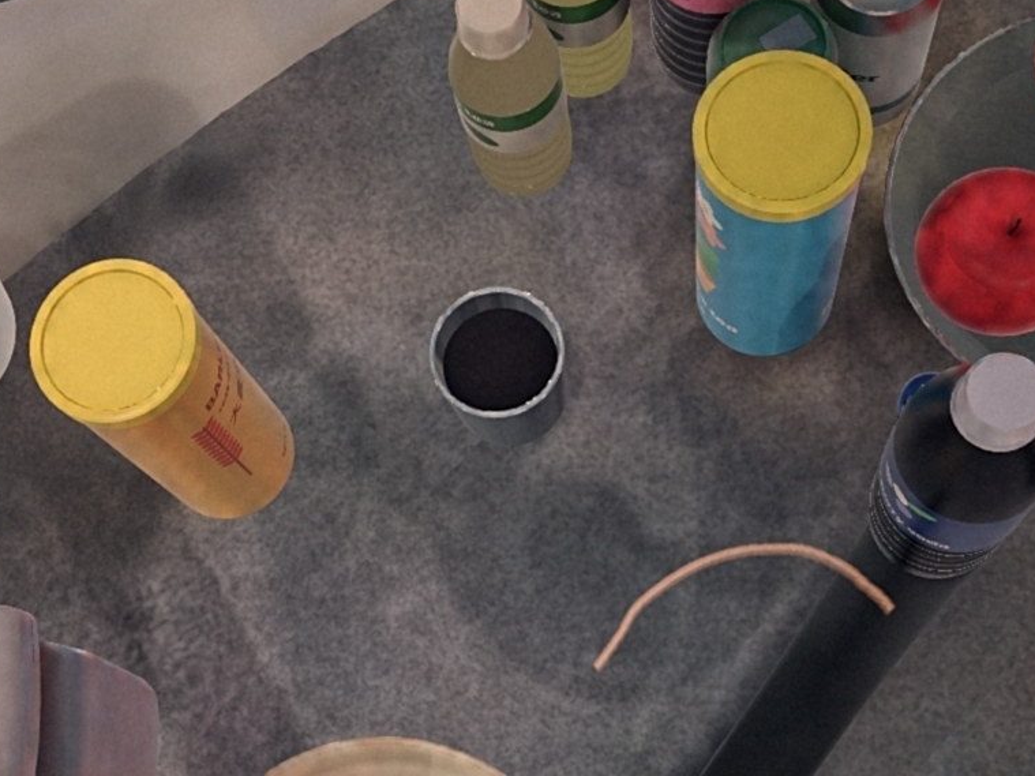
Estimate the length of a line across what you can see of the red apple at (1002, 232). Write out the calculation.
True span ≈ 7.5 cm
Endpoints: (1002, 167), (1002, 335)
Apparent span = 335 − 167 = 168 px
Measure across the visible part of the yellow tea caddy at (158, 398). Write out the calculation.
True span ≈ 6.3 cm
Endpoints: (112, 445), (219, 339)
Apparent span = √((219 − 112)² + (445 − 339)²) = 151 px
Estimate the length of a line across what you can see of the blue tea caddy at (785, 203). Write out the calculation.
True span ≈ 6.5 cm
Endpoints: (695, 203), (855, 203)
Apparent span = 855 − 695 = 160 px
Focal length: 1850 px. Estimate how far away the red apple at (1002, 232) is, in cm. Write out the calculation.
Distance from the camera = focal length × true span ÷ apparent span = 1850 × 7.5 ÷ 168 = 82.6 cm
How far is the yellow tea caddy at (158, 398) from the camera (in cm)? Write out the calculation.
Distance from the camera = focal length × true span ÷ apparent span = 1850 × 6.3 ÷ 151 = 77.2 cm
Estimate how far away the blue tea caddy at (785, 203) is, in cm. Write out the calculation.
Distance from the camera = focal length × true span ÷ apparent span = 1850 × 6.5 ÷ 160 = 75.2 cm
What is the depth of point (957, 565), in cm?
80.6
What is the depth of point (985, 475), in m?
0.685
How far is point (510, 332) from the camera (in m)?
0.864
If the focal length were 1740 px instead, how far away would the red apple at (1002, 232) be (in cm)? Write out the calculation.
Distance from the camera = focal length × true span ÷ apparent span = 1740 × 7.5 ÷ 168 = 77.7 cm
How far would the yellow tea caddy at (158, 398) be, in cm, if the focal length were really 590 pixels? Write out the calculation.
Distance from the camera = focal length × true span ÷ apparent span = 590 × 6.3 ÷ 151 = 24.6 cm
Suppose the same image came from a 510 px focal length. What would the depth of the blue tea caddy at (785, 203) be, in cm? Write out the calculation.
Distance from the camera = focal length × true span ÷ apparent span = 510 × 6.5 ÷ 160 = 20.7 cm
